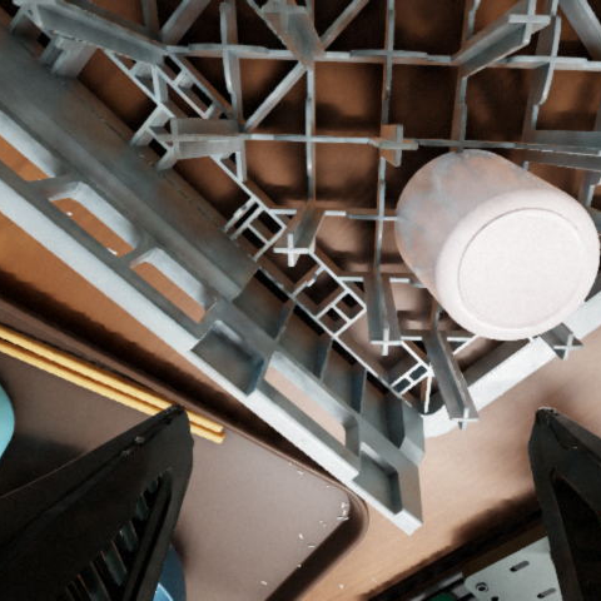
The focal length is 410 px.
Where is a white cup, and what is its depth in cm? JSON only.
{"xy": [463, 229], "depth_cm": 14.1}
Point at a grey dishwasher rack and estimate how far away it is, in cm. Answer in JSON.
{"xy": [92, 160], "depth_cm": 17.8}
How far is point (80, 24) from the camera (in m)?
0.14
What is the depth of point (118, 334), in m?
0.27
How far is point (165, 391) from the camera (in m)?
0.27
